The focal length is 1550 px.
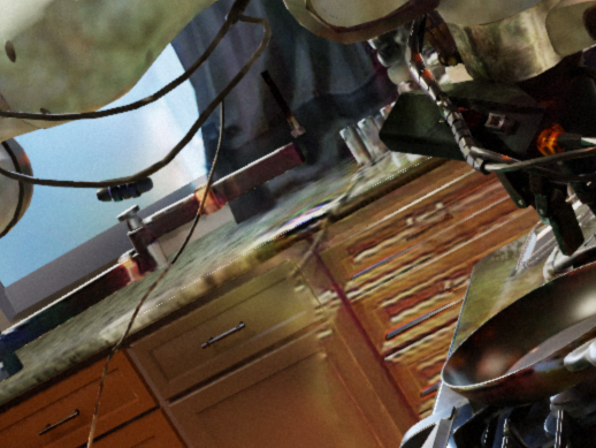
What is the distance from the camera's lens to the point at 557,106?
104.0cm

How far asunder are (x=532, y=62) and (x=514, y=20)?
33 millimetres

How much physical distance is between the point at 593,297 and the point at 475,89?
1.340 ft

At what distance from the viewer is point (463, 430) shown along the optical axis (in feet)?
4.34

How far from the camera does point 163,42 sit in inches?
44.81

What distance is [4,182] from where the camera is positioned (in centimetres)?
120.6

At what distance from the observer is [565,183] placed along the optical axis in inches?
43.47

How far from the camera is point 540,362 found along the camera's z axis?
1220mm

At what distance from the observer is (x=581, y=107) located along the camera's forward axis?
1.05 meters

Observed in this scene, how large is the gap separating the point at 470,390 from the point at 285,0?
0.40 metres

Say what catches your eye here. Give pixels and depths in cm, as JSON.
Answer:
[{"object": "frying pan", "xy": [571, 309], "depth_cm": 139.3}]

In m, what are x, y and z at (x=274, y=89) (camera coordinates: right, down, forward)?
(-0.026, -0.148, 1.701)

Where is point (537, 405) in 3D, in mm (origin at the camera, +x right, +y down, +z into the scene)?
(223, 169, 1439)

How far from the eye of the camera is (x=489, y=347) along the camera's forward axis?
139.4 centimetres
